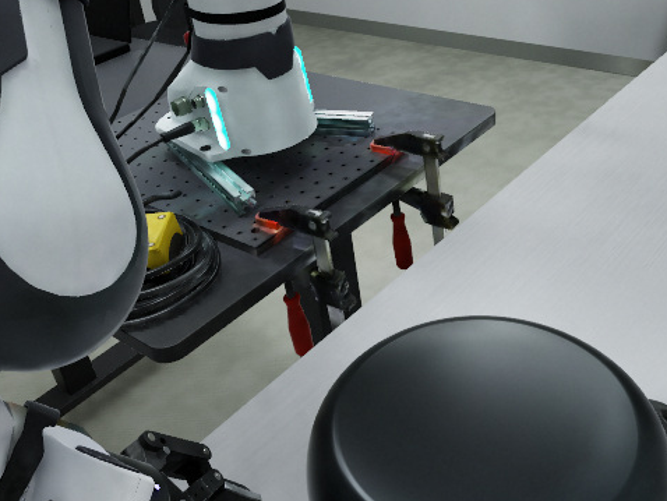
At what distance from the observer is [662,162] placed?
963mm

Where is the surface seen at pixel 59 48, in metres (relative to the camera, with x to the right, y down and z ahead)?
(-0.112, -0.083, 0.316)

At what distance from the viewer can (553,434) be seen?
0.474 metres

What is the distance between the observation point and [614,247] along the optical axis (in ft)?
2.696

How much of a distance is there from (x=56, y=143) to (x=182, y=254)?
484 mm

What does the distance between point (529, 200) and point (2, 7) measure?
0.727 meters

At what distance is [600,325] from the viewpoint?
720 mm

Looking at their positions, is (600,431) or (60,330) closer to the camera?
(60,330)

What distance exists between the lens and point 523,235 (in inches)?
34.03

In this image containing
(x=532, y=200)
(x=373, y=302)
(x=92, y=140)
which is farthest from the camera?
(x=532, y=200)

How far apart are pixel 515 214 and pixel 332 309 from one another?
24.6 centimetres

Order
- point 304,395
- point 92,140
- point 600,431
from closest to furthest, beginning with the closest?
point 92,140 < point 600,431 < point 304,395

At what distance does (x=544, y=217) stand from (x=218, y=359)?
145.0 centimetres

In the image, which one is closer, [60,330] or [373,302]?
[60,330]

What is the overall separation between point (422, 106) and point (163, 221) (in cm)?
46.3

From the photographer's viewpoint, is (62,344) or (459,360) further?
(459,360)

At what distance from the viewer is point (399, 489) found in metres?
0.455

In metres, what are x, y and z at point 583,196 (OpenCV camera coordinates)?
(0.305, -0.066, 0.919)

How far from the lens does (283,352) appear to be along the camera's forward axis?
2166mm

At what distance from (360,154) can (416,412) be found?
520 millimetres

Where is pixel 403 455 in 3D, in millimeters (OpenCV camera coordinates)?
(44, 126, 475)

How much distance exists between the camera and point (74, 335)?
296mm

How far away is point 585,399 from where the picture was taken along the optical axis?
0.494m
